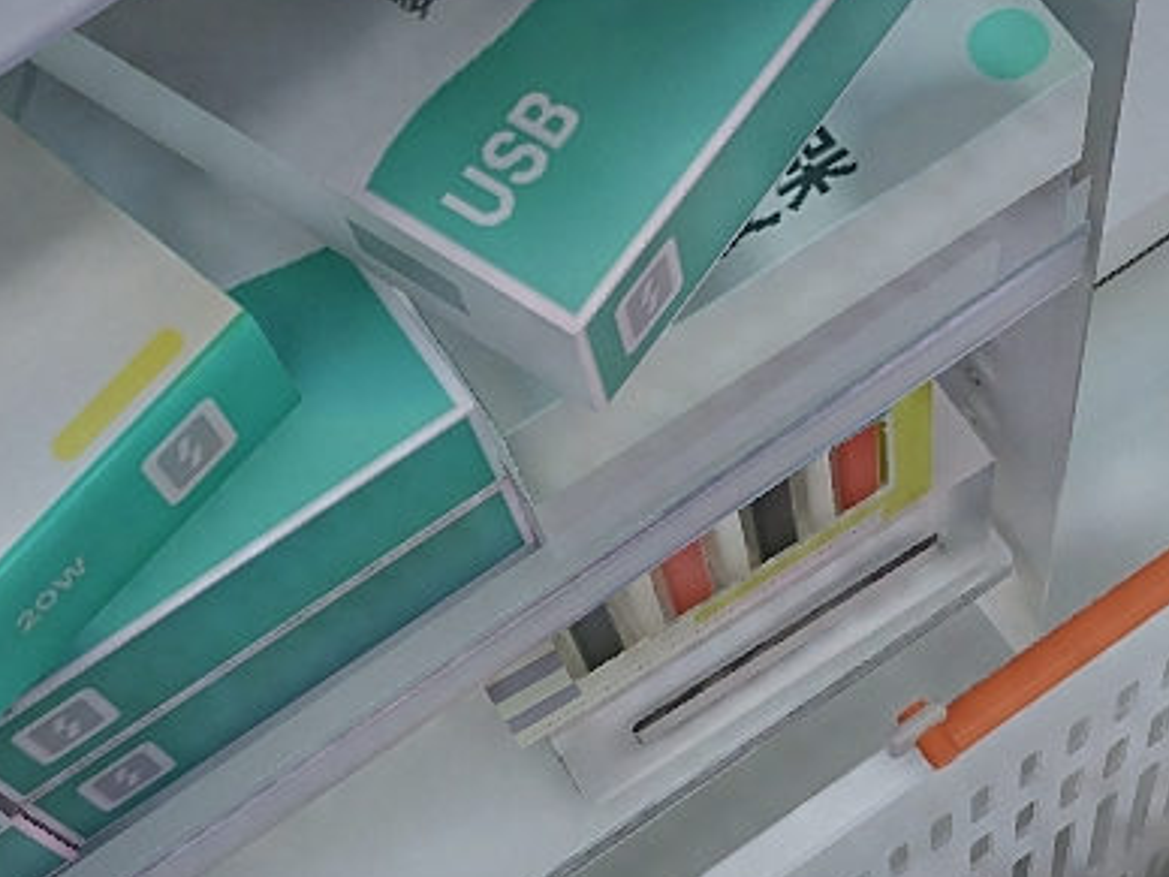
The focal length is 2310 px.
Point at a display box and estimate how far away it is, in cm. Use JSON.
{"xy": [607, 736], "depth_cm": 57.3}
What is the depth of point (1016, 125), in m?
0.373
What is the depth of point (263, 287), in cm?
37.8
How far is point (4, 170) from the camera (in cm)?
35.6
